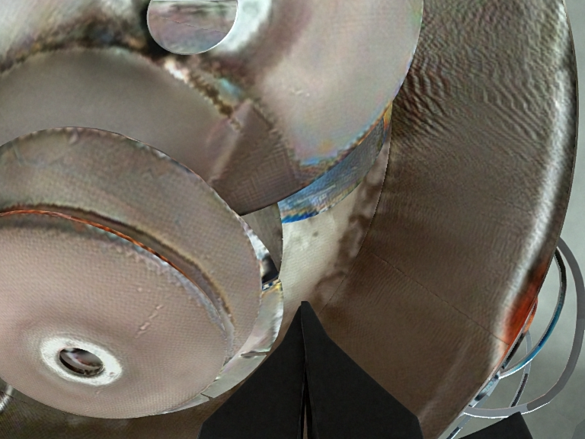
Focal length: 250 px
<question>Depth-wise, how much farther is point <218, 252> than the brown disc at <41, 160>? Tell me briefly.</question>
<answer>The depth of point <218, 252> exceeds that of the brown disc at <41, 160> by 3.0 cm.</answer>
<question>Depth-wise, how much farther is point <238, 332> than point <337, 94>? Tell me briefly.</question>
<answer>The depth of point <238, 332> exceeds that of point <337, 94> by 2.6 cm.</answer>
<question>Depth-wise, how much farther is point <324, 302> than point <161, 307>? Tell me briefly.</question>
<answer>The depth of point <324, 302> exceeds that of point <161, 307> by 7.2 cm.</answer>
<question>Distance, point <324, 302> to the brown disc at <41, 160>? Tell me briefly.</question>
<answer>Straight-line distance, point <324, 302> to the brown disc at <41, 160>: 13.1 cm.</answer>
